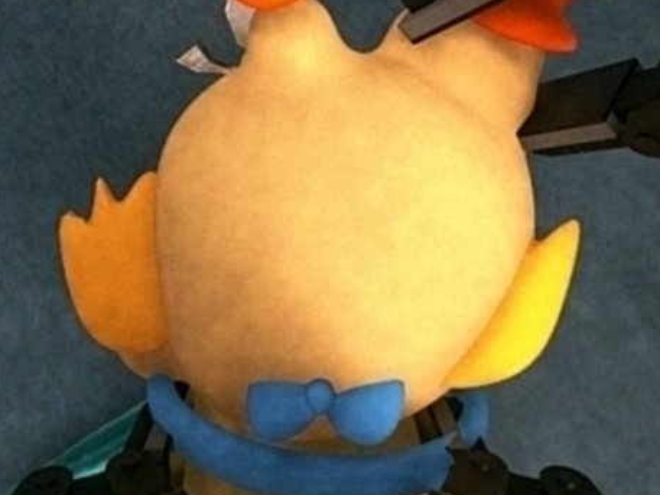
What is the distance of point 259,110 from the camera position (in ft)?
0.457

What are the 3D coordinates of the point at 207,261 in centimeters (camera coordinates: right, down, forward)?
(-2.9, 0.2, 13.7)

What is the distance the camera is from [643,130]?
133mm

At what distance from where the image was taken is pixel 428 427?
0.588 feet

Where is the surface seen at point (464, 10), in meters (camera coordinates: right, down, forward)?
(0.032, -0.058, 0.132)

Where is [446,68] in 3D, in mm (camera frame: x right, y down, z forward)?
(31, -50, 152)

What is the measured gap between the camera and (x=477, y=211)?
5.60 inches

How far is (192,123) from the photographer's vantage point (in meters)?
0.153

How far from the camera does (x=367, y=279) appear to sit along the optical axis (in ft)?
0.432

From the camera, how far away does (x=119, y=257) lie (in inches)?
6.46

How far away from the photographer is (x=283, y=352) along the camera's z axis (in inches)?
5.44

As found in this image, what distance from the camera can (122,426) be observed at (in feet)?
1.018
